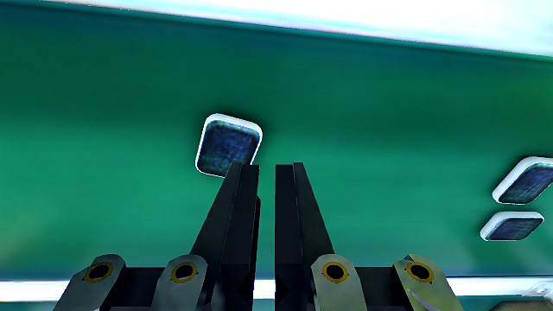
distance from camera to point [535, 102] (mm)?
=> 194
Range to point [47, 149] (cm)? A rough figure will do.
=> 19
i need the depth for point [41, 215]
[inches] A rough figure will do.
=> 9
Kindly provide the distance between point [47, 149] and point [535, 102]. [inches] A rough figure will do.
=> 13
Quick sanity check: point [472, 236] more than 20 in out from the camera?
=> no
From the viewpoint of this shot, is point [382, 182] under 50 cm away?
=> yes
